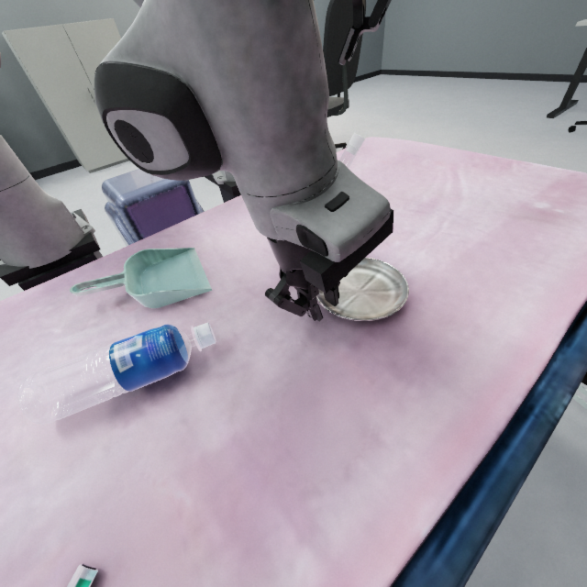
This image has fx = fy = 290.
The spot at pixel (465, 241): less than 1 m from camera? Reply YES or NO.
YES
Tell me if the clear plastic bottle at (173, 349) is nearer to the camera than 0.82 m. Reply YES or NO.
YES
Give me the depth of the green dustpan at (146, 285). I need it in m. Round it.
0.51 m
please estimate depth for the spot at pixel (335, 405)
I need it in m. Round it.
0.32 m
